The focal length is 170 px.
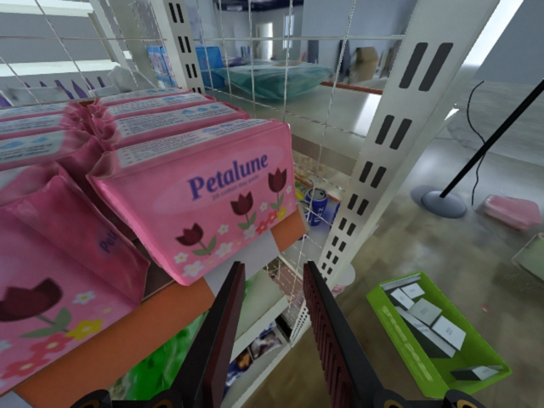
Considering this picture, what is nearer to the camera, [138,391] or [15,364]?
[15,364]

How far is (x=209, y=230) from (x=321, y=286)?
0.269ft

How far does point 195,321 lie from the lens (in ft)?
1.276

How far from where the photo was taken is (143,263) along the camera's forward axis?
5.71 inches

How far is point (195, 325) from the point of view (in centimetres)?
38.5

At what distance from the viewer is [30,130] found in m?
0.151

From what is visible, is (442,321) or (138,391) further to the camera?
(442,321)

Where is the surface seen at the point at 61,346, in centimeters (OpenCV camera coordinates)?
(-12.5, 8.4, 10.0)

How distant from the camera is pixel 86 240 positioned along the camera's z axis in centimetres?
9.9

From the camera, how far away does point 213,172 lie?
0.109 metres

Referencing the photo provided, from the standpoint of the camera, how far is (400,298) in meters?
0.836

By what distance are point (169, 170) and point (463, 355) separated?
1.420m

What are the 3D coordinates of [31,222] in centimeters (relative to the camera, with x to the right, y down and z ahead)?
(-10.8, 0.8, 7.6)

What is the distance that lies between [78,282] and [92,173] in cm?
6.3

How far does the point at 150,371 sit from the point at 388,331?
3.460 ft

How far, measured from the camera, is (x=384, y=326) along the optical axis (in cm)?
89.6

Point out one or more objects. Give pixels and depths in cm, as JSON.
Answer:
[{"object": "pink pad pack", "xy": [225, 195], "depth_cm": 12.0}, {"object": "white shelf structure", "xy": [413, 87], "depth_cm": 9.4}, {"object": "small box", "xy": [474, 371], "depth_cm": 68.0}, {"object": "teal bag", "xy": [306, 78], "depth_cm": 27.1}]

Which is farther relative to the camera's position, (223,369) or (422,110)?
(422,110)
